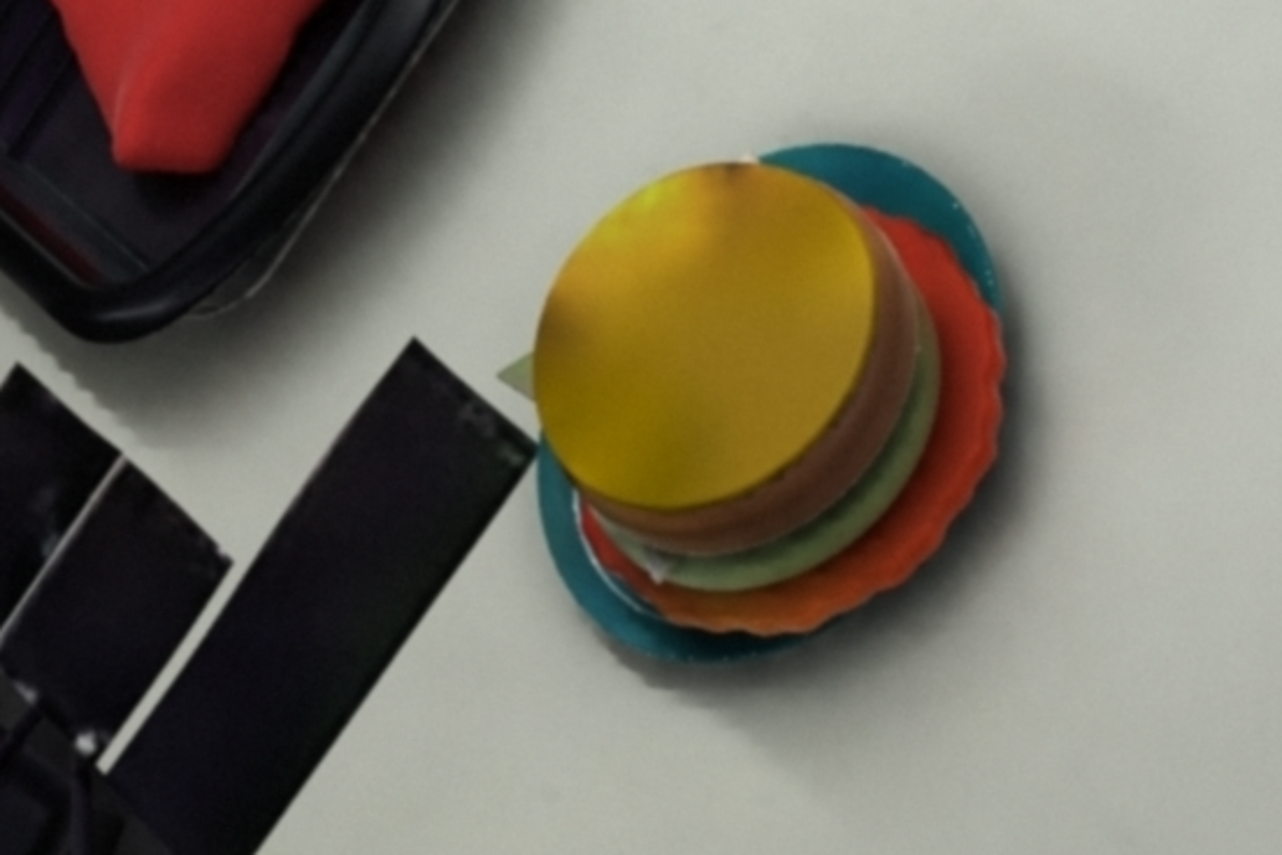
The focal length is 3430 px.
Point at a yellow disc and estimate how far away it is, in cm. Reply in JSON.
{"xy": [767, 338], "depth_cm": 56.6}
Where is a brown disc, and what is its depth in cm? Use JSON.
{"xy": [811, 472], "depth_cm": 55.2}
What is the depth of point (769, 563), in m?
0.567
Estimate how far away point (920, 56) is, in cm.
63.6
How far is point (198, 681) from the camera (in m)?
0.688
